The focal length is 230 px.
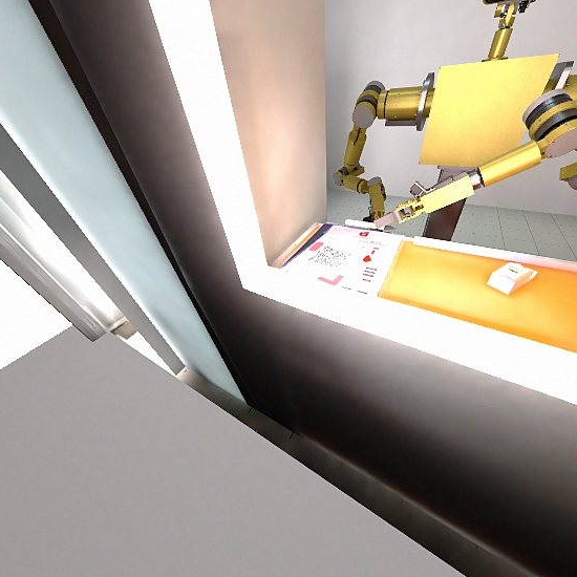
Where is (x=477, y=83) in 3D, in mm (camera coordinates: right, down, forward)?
(607, -649, 657)

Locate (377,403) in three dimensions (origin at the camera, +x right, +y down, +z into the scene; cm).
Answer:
(25.9, 32.7, 63.7)

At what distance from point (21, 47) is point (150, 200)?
36.1 centimetres

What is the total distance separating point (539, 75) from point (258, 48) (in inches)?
32.35

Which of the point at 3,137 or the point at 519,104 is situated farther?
the point at 3,137

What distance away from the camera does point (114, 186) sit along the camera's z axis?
0.673 metres

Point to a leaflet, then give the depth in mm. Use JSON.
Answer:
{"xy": [377, 273], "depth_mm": 499}

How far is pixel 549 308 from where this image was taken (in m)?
0.373

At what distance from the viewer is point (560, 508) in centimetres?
48.6

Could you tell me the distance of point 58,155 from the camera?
74.4 centimetres

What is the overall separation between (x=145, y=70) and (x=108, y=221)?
0.619 meters

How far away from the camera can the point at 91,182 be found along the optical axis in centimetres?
73.3

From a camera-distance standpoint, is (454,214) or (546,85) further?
(454,214)

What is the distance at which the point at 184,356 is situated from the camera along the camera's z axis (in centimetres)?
158.5

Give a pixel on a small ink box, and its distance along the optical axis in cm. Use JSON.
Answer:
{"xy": [506, 279], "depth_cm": 40.2}

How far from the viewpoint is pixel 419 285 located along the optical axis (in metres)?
0.460

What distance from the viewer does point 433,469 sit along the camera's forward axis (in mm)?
702

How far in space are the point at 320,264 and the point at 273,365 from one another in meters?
0.491

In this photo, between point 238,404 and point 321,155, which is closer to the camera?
point 321,155
